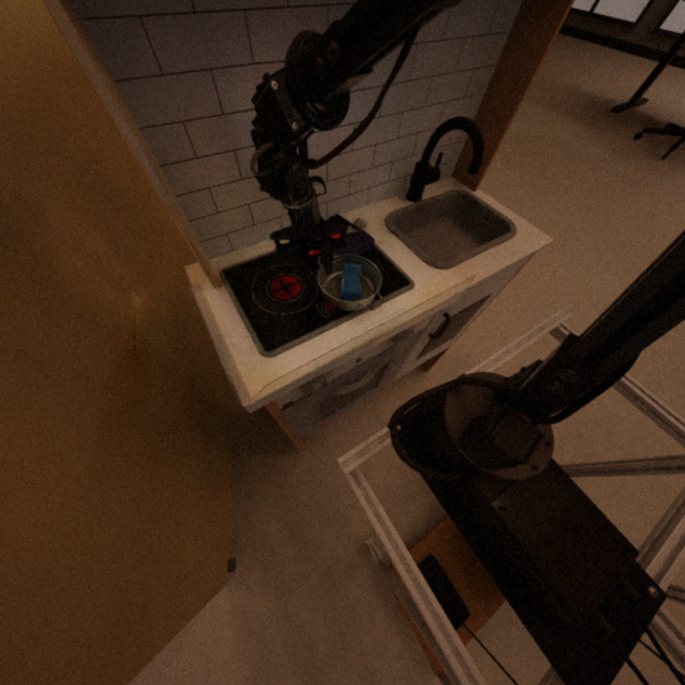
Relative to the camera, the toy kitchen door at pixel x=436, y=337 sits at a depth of 56.9 cm.
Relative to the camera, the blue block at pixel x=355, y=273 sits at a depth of 39.7 cm.
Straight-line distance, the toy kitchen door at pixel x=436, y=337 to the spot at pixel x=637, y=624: 43.7 cm.
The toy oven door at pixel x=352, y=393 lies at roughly 61.6 cm from the camera.
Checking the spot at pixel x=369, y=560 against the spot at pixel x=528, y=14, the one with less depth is the spot at pixel x=528, y=14.
